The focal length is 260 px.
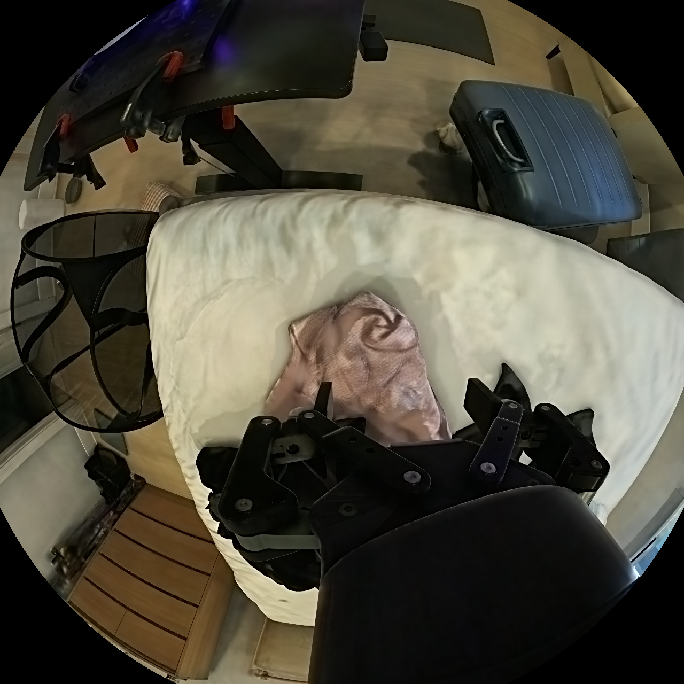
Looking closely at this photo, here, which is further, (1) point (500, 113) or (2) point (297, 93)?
(1) point (500, 113)

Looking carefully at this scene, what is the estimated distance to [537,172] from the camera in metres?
0.43

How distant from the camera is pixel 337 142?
76.1cm

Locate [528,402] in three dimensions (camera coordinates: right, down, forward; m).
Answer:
(0.276, 0.089, 0.313)

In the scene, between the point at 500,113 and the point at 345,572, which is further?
the point at 500,113

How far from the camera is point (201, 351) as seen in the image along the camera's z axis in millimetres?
320

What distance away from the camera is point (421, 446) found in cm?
9.3

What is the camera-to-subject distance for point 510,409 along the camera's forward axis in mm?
106

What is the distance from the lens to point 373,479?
0.07 metres

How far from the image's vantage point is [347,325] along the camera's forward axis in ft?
0.84

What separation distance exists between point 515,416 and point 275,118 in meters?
1.14

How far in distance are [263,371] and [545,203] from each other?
0.72m

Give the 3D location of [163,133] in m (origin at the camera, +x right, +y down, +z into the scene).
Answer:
(-0.190, -0.221, 0.167)

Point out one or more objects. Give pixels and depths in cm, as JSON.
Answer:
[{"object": "blue-grey suitcase", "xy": [568, 166], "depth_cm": 40.4}]

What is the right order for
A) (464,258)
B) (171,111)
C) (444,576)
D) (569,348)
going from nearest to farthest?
1. (444,576)
2. (171,111)
3. (464,258)
4. (569,348)

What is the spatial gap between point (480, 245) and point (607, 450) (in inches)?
25.21

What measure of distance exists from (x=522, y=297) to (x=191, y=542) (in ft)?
6.41

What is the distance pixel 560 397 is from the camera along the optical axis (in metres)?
0.32
